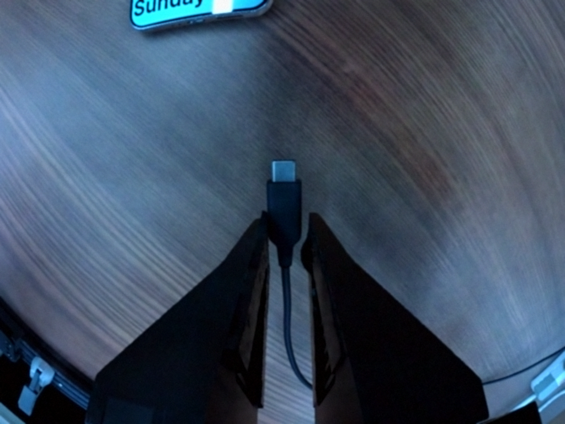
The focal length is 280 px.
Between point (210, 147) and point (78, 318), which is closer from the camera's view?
point (210, 147)

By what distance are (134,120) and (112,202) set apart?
50 mm

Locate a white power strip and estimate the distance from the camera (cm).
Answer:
(555,373), 18.6 cm

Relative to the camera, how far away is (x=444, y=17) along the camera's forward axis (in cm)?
10.0

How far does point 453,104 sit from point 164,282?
0.632 feet

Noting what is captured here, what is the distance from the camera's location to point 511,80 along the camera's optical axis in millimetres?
107

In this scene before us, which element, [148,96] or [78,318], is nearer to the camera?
[148,96]

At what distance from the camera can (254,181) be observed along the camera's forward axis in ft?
0.443

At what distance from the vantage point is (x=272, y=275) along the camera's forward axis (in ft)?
0.506

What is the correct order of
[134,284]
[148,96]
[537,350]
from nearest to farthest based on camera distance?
[148,96], [134,284], [537,350]

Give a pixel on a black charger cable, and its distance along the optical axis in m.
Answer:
[288, 287], 0.109 m

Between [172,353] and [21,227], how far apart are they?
0.221m

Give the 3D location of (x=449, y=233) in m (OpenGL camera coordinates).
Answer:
(0.096, -0.013, -0.141)

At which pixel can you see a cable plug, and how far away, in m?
(284,234), 0.100 m

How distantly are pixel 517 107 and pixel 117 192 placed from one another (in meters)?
0.234

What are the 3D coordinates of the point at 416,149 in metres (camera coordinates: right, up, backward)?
(0.067, 0.031, -0.126)

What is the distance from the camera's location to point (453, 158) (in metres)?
0.126

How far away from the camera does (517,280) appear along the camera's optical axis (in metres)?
0.153

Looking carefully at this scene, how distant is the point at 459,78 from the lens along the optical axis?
11.1 cm

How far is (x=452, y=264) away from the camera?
149mm
